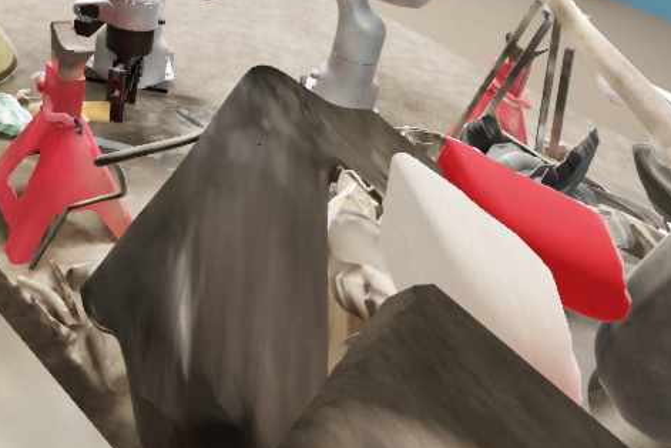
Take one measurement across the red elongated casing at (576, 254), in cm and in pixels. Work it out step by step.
Physical size ≈ 15.8 cm
Edges: (480, 151), (629, 311)
Size in the image = √((629 − 480)² + (311 − 151)²) = 219 px
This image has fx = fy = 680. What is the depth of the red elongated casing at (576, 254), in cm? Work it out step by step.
Distance = focal length × physical size ÷ size in the image = 680 × 15.8 ÷ 219 = 49.1 cm
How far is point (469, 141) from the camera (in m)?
1.060
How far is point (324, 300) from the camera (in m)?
0.692
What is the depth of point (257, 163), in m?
0.768
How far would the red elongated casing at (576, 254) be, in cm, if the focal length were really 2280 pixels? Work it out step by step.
Distance = focal length × physical size ÷ size in the image = 2280 × 15.8 ÷ 219 = 164.5 cm
